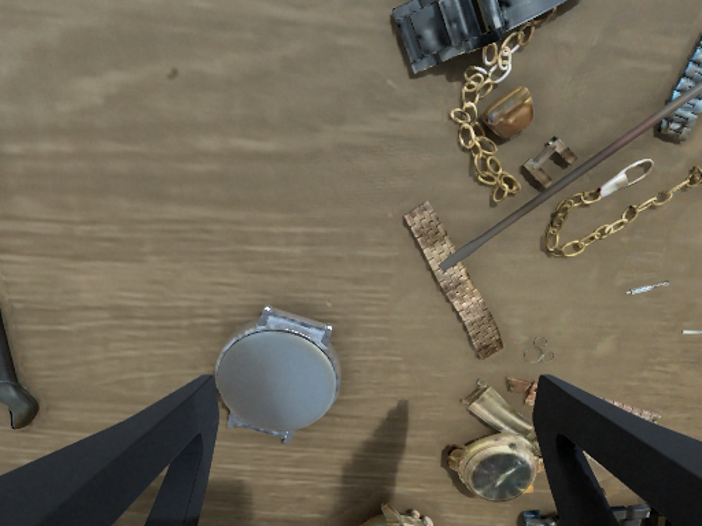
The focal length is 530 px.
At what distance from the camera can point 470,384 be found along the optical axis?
21.1 cm

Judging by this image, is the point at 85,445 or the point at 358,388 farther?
the point at 358,388

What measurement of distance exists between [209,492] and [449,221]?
0.161 m

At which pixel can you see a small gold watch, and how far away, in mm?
(516,463), 212 mm

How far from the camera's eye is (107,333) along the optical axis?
0.205 metres

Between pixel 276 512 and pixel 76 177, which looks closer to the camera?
pixel 76 177

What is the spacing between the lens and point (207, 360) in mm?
209

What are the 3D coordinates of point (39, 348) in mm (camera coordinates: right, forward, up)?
(-123, 209, -34)

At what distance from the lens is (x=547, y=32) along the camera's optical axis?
0.160 meters

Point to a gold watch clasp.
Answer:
(506, 417)

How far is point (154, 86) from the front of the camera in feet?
0.554

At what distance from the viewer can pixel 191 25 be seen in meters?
0.162

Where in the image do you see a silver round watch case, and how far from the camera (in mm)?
(288, 381), 198 mm

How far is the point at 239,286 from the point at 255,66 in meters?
0.078

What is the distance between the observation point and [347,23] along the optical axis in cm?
16.0

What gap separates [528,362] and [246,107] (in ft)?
0.460

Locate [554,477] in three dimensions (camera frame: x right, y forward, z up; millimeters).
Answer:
(46, 120, -48)

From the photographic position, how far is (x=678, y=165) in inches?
6.88

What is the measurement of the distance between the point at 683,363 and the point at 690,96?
0.341ft

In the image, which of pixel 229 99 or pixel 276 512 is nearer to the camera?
pixel 229 99

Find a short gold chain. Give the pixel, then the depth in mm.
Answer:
[487,74], 163 mm
